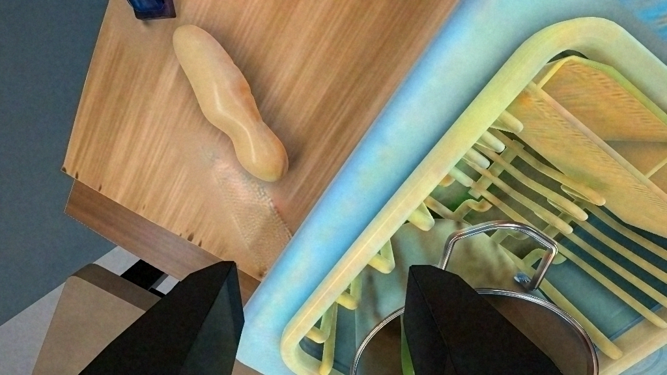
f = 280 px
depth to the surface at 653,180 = 122 millimeters
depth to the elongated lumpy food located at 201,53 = 149 millimeters
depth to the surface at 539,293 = 113 millimeters
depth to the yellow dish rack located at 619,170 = 100 millimeters
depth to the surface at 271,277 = 132 millimeters
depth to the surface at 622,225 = 143 millimeters
